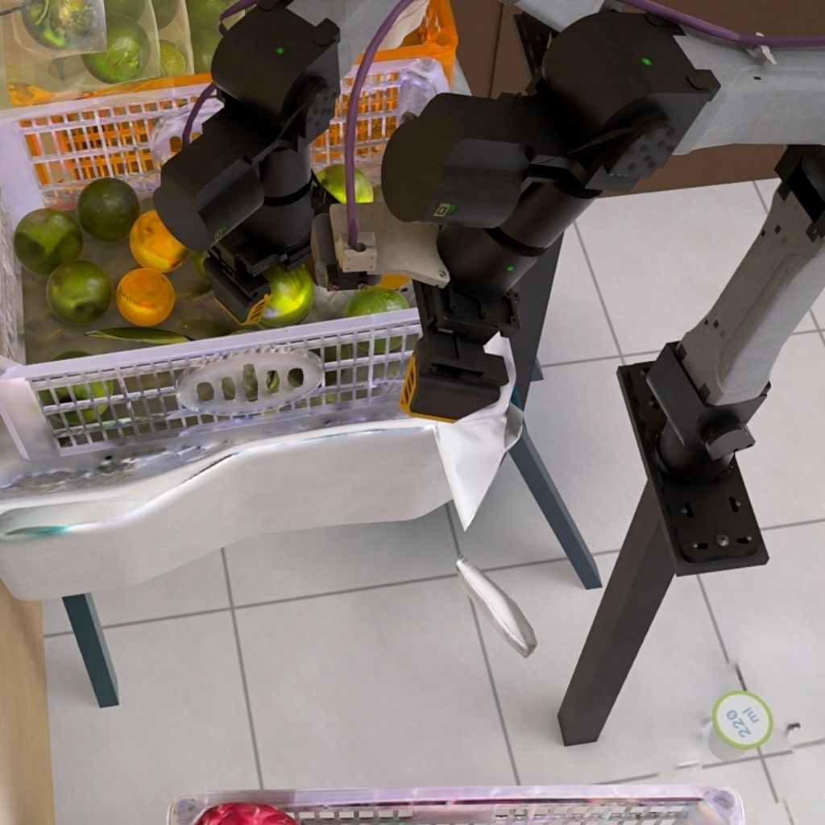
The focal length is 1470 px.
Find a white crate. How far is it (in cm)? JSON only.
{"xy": [697, 801], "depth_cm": 120.0}
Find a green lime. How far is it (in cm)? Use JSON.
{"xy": [73, 290], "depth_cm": 128.7}
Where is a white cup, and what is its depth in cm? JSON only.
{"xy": [747, 710], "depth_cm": 179.7}
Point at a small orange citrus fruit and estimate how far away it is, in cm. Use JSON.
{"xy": [138, 301], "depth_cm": 129.4}
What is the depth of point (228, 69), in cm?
103.0
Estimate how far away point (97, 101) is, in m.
1.31
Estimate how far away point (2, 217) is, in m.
1.34
